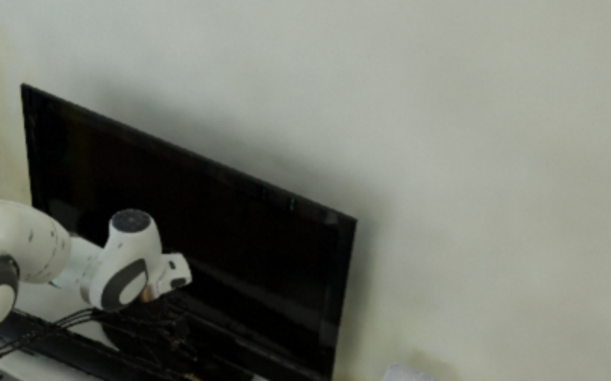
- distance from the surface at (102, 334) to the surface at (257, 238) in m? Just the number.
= 0.55
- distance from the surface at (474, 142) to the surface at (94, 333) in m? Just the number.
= 1.04
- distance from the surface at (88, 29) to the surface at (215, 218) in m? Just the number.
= 0.50
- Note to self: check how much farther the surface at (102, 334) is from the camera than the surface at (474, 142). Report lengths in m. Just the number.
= 0.54
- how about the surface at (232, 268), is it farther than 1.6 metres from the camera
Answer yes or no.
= yes
